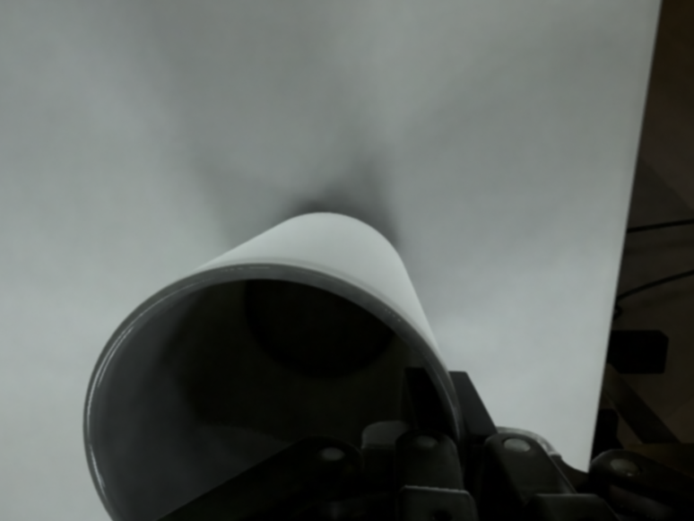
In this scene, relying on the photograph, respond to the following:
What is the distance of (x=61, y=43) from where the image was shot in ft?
0.827

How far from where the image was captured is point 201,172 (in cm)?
26.2

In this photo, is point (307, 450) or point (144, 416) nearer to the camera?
point (307, 450)

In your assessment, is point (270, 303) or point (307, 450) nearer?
point (307, 450)

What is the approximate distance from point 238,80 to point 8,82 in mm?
93

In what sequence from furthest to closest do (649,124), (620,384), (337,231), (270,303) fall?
(649,124), (620,384), (270,303), (337,231)

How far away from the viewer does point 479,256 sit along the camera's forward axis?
10.43 inches

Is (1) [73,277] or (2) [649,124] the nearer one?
(1) [73,277]

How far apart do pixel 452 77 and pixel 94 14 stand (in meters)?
0.139

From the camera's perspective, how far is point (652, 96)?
93.9 centimetres

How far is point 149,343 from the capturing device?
0.512 feet

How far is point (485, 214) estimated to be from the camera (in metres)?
0.260

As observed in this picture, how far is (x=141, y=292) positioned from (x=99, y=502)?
0.113 meters

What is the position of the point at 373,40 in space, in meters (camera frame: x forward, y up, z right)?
(0.246, 0.083, 0.010)

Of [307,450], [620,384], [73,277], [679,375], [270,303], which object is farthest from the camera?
[679,375]

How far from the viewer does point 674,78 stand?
3.057 ft

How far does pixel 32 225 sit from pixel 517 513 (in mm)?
240

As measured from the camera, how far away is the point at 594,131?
250 millimetres

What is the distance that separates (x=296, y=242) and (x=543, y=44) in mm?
142

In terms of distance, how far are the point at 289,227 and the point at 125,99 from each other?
0.106 m

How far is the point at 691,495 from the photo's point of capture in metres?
0.109

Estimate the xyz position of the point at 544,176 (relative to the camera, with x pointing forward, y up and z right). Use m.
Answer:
(0.255, 0.033, 0.078)

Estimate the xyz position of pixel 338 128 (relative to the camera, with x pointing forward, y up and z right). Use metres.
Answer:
(0.255, 0.052, -0.003)
